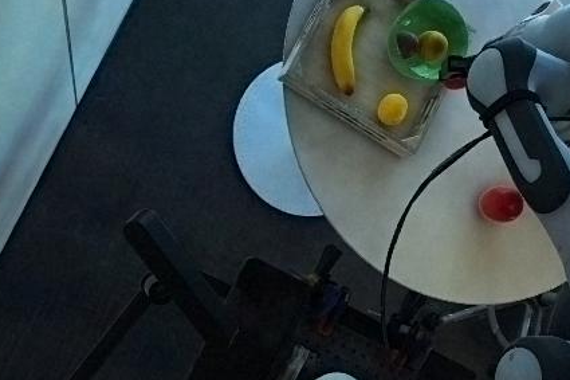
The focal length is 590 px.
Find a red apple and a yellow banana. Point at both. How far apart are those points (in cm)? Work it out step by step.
Red apple: at (496, 208), depth ≈ 117.5 cm
Yellow banana: at (345, 43), depth ≈ 111.1 cm
Gap across the image ≈ 43.9 cm
Depth gap = 117.5 - 111.1 = 6.4 cm
Total distance = √(gap across the image² + depth gap²) = √(43.9² + 6.4²) = 44.4 cm
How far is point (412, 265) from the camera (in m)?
1.21
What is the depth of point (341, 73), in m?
1.12
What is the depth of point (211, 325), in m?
0.63
